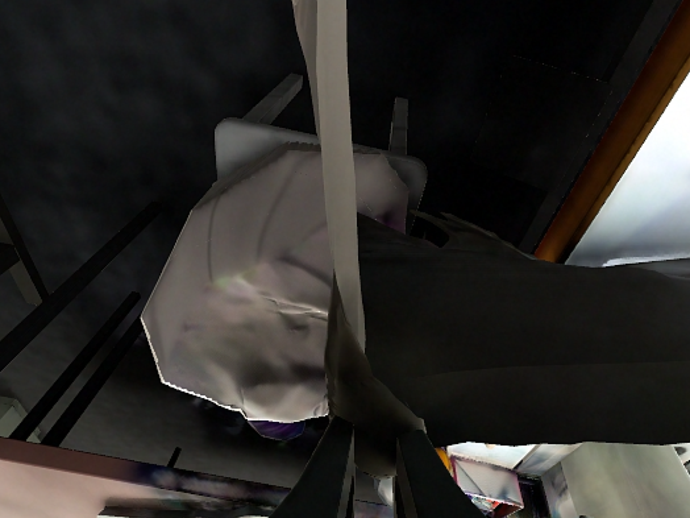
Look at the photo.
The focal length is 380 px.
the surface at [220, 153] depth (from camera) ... 23.9in.
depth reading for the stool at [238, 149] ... 23.5in.
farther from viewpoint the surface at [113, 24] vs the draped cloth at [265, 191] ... The surface at [113, 24].
